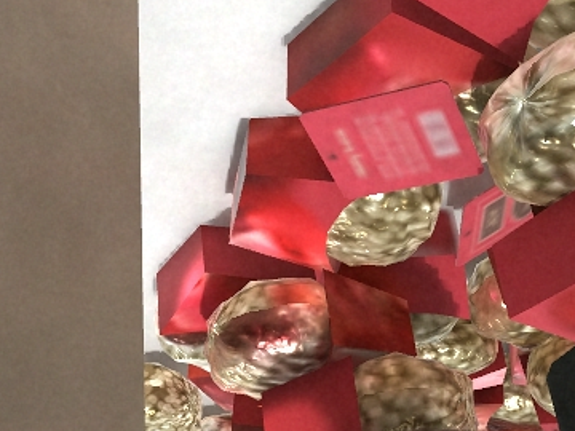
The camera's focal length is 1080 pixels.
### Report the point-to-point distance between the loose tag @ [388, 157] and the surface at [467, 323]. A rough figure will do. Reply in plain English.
The estimated distance from the surface at [467, 323] to the loose tag @ [388, 157] is 20 centimetres.

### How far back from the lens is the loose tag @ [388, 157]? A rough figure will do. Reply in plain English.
The camera sees the loose tag @ [388, 157] at a depth of 41 centimetres.

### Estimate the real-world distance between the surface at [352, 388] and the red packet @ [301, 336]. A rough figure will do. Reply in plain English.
The red packet @ [301, 336] lies at a distance from the surface at [352, 388] of about 3 centimetres.

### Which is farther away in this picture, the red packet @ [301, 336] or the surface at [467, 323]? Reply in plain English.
Comparing how far the red packet @ [301, 336] and the surface at [467, 323] are from the camera, the farther is the surface at [467, 323].

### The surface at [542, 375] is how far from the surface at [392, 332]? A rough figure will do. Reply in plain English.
The surface at [542, 375] lies at a distance from the surface at [392, 332] of about 9 centimetres.

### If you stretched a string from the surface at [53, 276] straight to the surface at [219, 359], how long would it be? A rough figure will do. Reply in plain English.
Between the surface at [53, 276] and the surface at [219, 359], the distance is 23 centimetres.

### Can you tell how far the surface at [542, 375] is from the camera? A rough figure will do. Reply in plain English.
Relative to the camera, the surface at [542, 375] sits at a depth of 54 centimetres.

